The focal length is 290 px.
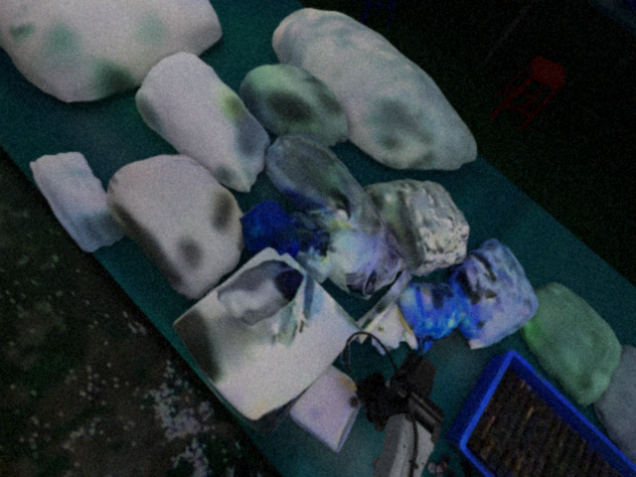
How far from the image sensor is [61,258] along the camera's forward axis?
1.495 metres

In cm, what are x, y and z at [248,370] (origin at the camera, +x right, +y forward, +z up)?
(-15.6, 66.3, -29.7)

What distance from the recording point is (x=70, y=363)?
1341 mm

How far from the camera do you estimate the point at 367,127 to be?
100.4 cm

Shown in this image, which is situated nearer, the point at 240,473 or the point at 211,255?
the point at 211,255

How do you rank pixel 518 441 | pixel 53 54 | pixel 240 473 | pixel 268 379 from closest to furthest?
1. pixel 268 379
2. pixel 518 441
3. pixel 53 54
4. pixel 240 473

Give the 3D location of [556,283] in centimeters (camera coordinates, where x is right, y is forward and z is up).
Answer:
(82.4, 101.3, -15.6)

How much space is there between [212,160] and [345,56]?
0.568 metres

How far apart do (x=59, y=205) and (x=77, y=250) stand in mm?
975

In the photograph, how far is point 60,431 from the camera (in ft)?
4.092

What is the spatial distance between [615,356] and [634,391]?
0.319 ft

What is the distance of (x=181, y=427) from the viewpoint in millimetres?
1323

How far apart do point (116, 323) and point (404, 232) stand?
142.8 cm

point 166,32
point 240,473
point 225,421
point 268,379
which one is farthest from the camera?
point 225,421

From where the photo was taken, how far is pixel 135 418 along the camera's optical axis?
4.288 ft

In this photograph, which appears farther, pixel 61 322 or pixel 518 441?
pixel 61 322

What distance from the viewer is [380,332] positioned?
32.79 inches

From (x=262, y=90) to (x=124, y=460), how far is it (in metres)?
1.586

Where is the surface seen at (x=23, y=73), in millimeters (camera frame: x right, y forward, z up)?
(-879, 877, 494)

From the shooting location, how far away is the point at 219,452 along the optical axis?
1.313m

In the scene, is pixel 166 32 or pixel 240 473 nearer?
pixel 166 32

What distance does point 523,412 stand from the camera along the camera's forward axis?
78.8cm

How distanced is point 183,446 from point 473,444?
120.7 cm
